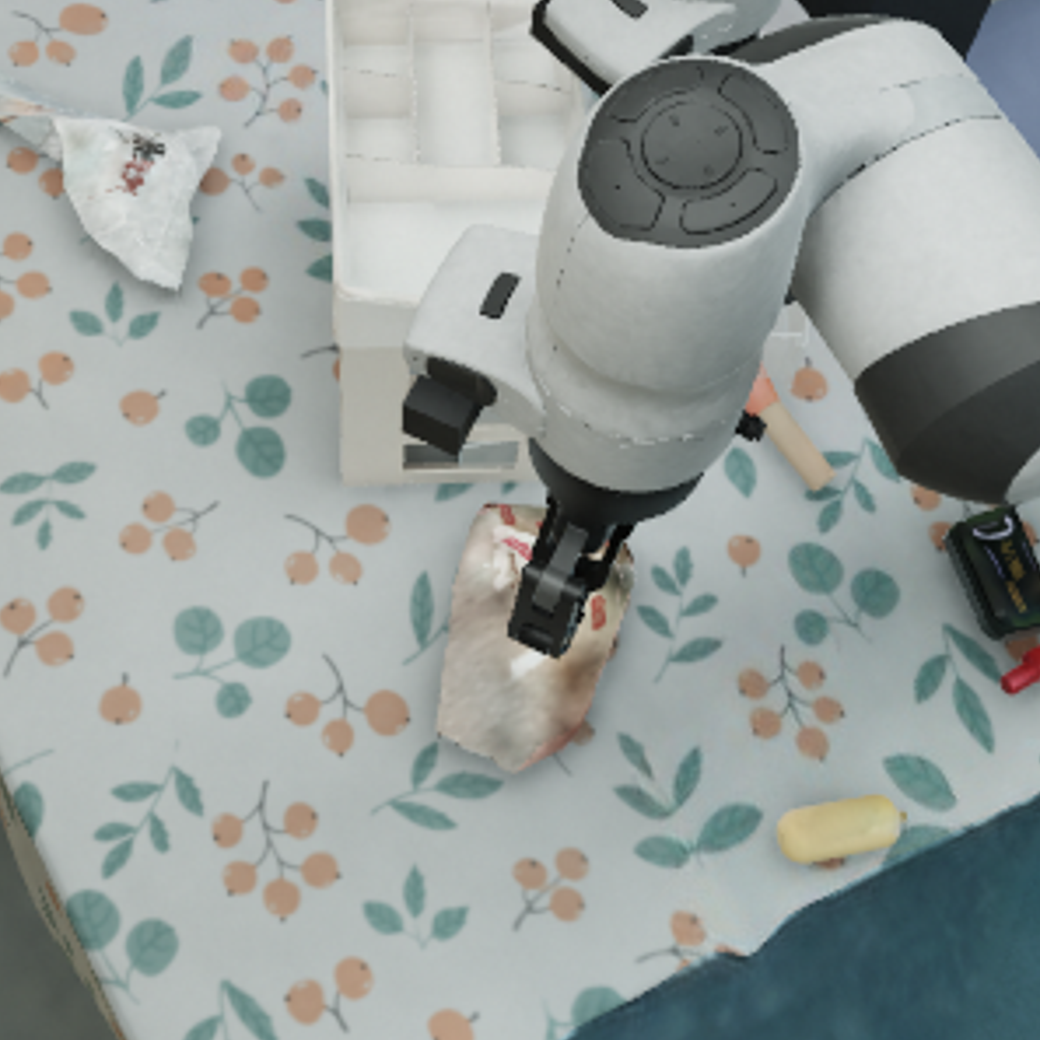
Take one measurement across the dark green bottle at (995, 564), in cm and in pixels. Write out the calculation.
Real size ≈ 7.8 cm
Endpoints: (974, 515), (1026, 636)
Size in the image = √((1026 - 974)² + (636 - 515)²) = 132 px
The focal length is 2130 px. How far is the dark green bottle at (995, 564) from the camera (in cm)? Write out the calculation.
Depth = focal length × real size / size in the image = 2130 × 7.8 / 132 = 125.9 cm
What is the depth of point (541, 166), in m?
1.205
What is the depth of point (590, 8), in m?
1.075
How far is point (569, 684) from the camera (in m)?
1.240
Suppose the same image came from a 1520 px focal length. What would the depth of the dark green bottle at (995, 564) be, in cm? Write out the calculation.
Depth = focal length × real size / size in the image = 1520 × 7.8 / 132 = 89.8 cm
